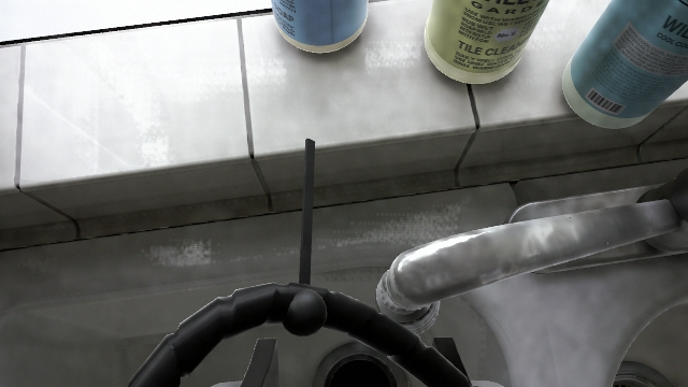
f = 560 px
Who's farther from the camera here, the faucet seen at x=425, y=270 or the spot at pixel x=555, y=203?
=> spot at pixel x=555, y=203
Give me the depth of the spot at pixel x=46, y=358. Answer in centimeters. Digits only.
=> 51.0
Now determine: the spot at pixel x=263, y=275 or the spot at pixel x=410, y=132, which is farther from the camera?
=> spot at pixel x=263, y=275
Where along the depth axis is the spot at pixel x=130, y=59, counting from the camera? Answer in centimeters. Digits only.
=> 39.6
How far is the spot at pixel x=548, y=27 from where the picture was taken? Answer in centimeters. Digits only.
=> 40.2
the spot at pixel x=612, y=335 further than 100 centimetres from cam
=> No.
